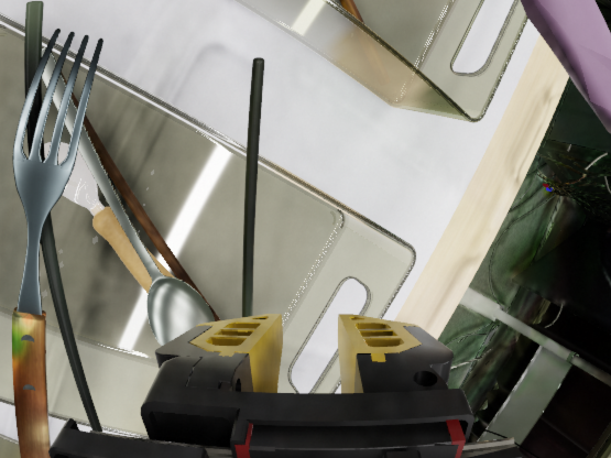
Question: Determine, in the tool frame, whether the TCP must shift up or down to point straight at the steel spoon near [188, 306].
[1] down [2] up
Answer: 1

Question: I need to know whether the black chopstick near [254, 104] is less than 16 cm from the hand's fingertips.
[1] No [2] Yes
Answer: 2

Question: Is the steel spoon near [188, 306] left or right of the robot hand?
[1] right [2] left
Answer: 2

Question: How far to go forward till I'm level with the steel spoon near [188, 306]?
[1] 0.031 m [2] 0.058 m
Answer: 2

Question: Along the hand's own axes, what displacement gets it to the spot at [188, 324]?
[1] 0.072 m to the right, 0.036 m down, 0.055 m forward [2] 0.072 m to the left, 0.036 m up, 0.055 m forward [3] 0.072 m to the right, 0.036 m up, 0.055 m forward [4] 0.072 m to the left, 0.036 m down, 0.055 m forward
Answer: 4

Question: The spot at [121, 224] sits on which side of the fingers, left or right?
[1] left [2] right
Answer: 1

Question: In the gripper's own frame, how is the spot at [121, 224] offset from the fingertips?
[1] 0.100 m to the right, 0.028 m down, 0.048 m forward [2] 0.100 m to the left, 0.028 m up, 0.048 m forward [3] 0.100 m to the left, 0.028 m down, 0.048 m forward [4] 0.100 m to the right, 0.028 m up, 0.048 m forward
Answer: 2

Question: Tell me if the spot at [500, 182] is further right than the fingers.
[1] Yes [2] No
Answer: 1

